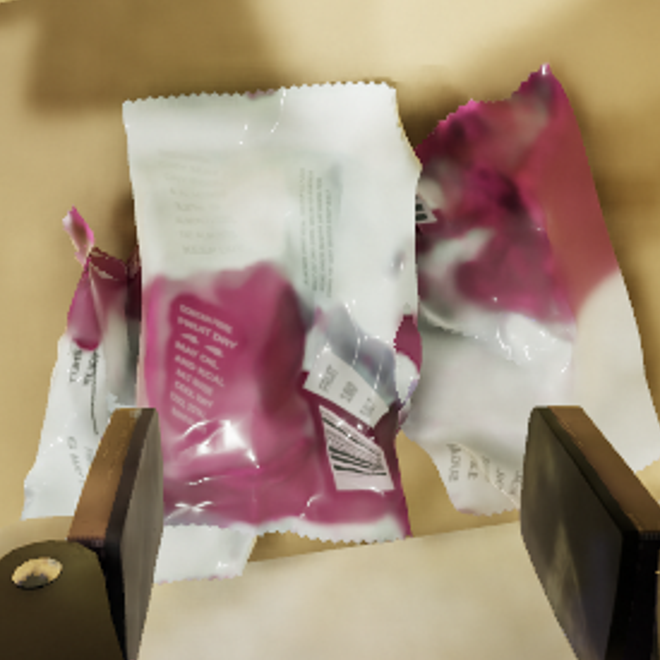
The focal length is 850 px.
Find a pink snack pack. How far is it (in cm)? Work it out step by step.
Location: (327, 246)
Edges: (269, 89), (291, 532)
Size in pixels = √((291 − 269)² + (532 − 89)²) = 444 px
Physical size ≈ 10.5 cm
Distance = focal length × physical size / size in pixels = 850 × 10.5 / 444 = 20.1 cm
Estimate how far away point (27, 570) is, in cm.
8.6
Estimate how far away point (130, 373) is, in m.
0.215
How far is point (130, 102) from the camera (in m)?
0.212
